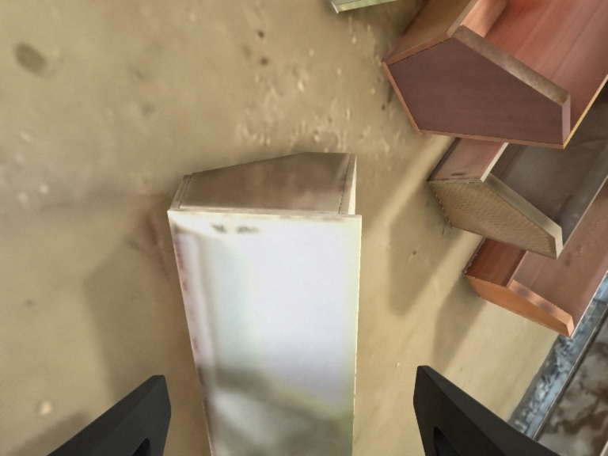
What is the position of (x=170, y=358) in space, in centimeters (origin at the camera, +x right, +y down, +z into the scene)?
(-4.7, 4.6, 13.2)

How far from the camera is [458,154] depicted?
0.607 ft

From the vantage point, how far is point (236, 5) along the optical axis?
0.110 meters

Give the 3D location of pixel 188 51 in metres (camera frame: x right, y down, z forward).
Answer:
(-0.032, -0.050, 0.106)

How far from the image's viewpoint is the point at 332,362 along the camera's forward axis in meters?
0.095

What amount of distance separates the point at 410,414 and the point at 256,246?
0.237 meters

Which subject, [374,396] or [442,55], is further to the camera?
[374,396]

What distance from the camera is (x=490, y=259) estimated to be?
0.237 m

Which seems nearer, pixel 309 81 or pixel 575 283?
pixel 309 81

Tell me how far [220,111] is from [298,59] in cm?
3.4

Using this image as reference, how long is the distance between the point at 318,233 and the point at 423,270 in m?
0.154

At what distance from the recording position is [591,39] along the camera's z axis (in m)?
0.145

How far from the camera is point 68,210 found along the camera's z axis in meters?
0.099

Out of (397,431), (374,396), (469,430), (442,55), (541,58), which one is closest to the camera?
(469,430)

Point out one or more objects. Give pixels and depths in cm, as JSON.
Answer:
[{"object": "pale wooden box", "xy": [264, 273], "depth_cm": 8.8}]

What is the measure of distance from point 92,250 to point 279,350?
0.196ft

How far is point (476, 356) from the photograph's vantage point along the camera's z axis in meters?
0.310

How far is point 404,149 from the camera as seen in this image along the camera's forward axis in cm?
17.5
